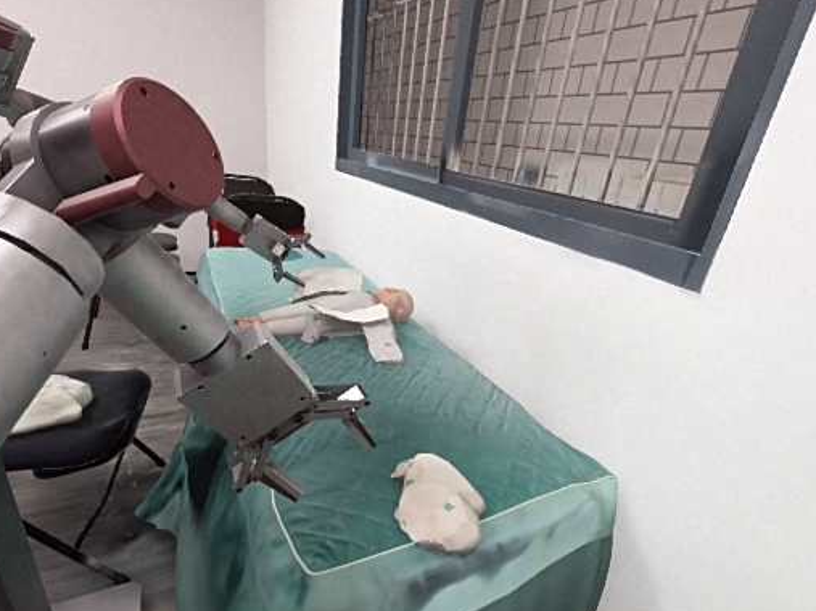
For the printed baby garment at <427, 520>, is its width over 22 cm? No
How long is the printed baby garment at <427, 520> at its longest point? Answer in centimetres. About 17.2 cm
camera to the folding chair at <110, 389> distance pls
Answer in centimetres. About 121.5 cm
